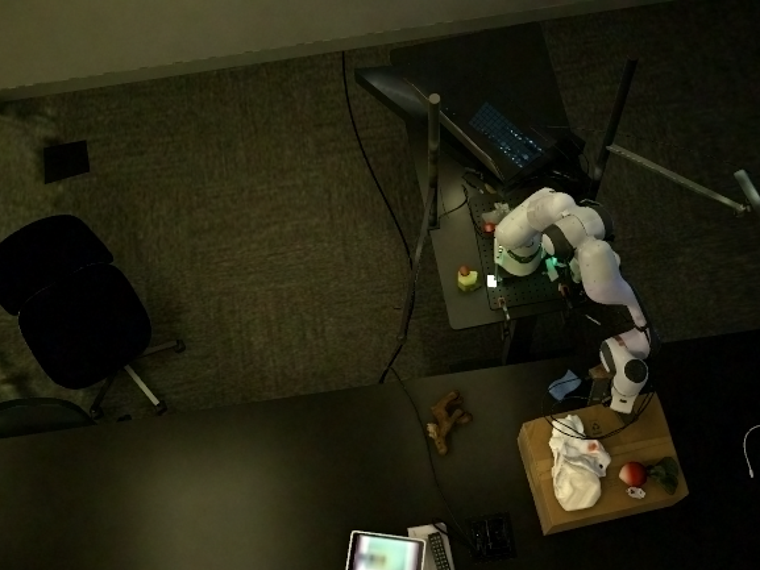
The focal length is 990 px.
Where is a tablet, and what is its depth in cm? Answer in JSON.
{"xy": [374, 566], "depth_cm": 336.2}
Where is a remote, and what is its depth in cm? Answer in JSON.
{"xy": [437, 558], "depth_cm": 340.4}
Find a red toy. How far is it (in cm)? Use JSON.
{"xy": [635, 478], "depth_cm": 314.5}
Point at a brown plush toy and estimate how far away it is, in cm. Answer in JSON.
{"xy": [440, 435], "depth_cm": 351.7}
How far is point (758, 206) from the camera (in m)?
3.026
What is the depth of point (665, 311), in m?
4.436
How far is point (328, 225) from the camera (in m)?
4.684
